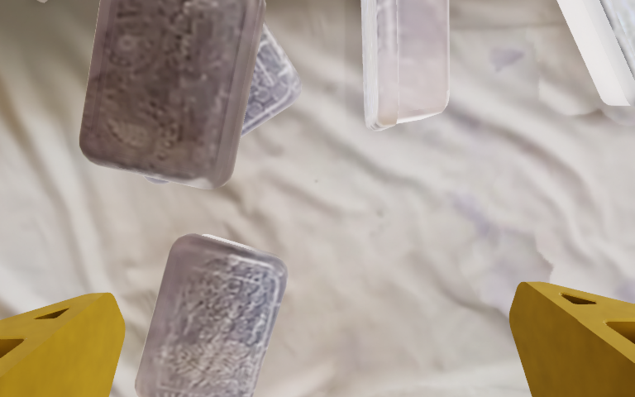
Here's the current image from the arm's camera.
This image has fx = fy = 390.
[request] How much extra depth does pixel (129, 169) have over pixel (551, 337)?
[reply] about 0.150 metres
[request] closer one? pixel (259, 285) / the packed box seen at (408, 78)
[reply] the packed box seen at (408, 78)
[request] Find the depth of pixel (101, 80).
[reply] about 0.225 metres
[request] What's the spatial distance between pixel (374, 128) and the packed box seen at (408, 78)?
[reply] about 0.051 metres
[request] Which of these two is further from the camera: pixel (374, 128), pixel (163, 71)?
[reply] pixel (374, 128)
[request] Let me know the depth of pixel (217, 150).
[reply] about 0.231 metres
